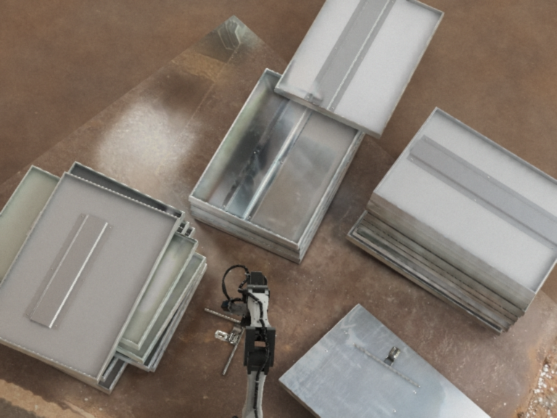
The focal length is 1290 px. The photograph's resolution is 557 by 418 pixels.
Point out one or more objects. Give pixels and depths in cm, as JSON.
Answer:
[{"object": "metal rod", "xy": [235, 332], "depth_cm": 431.4}, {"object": "silver metal panel", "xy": [355, 385], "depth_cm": 420.3}]

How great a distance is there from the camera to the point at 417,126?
4.792 meters

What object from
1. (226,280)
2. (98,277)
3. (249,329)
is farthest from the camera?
(226,280)

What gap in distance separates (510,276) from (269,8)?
1.515 m

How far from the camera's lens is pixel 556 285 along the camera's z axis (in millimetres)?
4529

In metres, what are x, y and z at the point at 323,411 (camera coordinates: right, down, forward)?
(0.145, 0.648, 4.126)

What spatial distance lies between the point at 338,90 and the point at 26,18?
121.0 cm

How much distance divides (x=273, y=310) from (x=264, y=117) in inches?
28.80

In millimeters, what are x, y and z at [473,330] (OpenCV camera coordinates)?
(668, 417, 4414)

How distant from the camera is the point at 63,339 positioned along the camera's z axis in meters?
4.021

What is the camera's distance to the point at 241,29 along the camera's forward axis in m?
4.918

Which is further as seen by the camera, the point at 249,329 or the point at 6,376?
the point at 6,376

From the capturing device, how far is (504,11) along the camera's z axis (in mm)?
5089

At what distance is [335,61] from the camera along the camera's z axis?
4.747 m

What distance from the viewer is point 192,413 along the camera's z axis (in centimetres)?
417.7

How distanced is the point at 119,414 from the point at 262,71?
1439 millimetres

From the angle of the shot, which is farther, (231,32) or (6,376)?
(231,32)

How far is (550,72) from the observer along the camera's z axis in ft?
16.307
